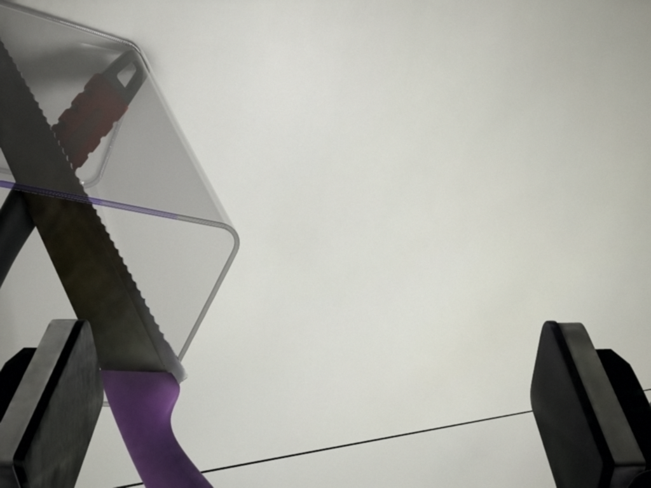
In terms of depth, which comes first from the camera: the spot at pixel (x=527, y=464) or the spot at pixel (x=158, y=361)?
Answer:
spot at pixel (x=158, y=361)
is the camera less than 240mm away from the spot at pixel (x=75, y=294)
(yes/no)
Answer:
no
Which one is farther, camera-wise: the spot at pixel (x=522, y=487) or the spot at pixel (x=105, y=383)?
Answer:
spot at pixel (x=522, y=487)
Check whether the spot at pixel (x=371, y=450) lies at a greater depth than the spot at pixel (x=642, y=443). (yes/no)
Answer:
yes
How far apart are the spot at pixel (x=75, y=294) and the spot at pixel (x=642, y=443) in real space, point to point? Answer in mm.
Answer:
273
